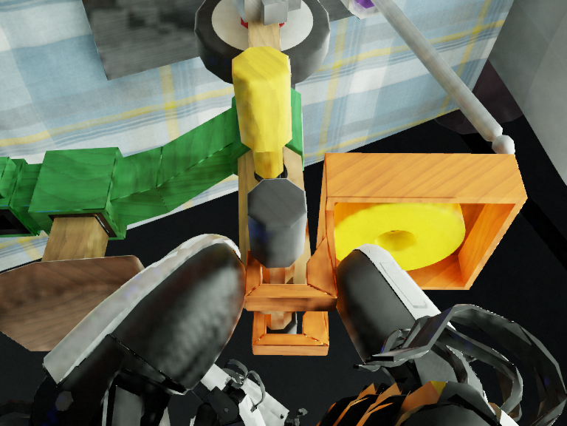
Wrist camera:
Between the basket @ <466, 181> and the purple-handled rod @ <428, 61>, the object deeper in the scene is the purple-handled rod.
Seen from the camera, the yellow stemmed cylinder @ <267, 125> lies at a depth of 147 millimetres.
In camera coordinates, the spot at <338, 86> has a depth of 363 millimetres.
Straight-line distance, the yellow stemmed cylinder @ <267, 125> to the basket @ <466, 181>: 58 millimetres.
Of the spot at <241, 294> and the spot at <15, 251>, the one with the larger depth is the spot at <15, 251>.
